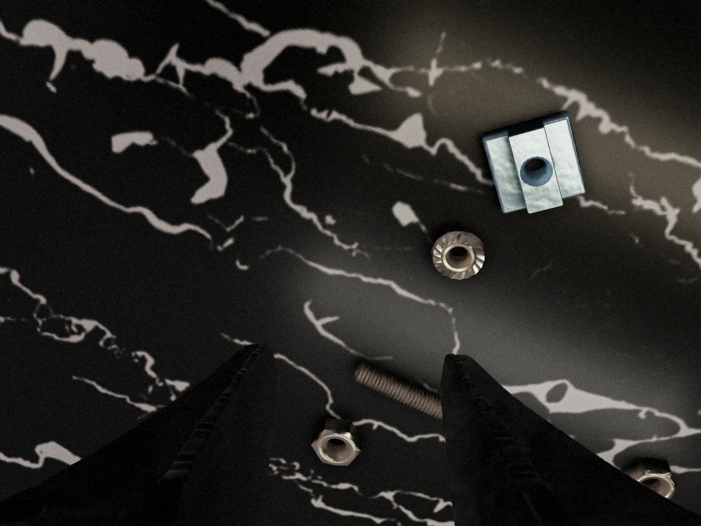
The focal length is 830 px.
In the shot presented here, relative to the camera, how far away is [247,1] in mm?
184

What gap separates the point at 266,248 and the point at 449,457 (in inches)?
3.52

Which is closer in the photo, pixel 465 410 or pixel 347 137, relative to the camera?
pixel 465 410

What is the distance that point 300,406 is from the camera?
0.24 m

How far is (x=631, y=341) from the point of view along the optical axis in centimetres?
21.4

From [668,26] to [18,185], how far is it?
0.16m

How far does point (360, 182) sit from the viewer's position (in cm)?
20.2

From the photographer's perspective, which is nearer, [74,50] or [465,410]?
[465,410]

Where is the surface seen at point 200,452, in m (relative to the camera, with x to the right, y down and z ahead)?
(-0.017, 0.021, 0.093)

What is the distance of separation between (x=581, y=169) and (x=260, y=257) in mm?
83

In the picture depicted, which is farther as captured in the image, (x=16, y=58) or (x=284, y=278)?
(x=284, y=278)

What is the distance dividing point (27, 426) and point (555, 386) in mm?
157

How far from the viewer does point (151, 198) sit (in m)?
0.21

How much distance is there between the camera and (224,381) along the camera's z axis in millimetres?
122

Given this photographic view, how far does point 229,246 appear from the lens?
0.706 ft

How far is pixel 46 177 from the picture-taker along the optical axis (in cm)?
21.2

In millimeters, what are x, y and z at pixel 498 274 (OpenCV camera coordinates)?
(37, 3, 210)

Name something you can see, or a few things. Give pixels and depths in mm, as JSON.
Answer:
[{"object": "small nut", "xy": [344, 455], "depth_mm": 237}, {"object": "screw", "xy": [387, 385], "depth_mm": 223}]
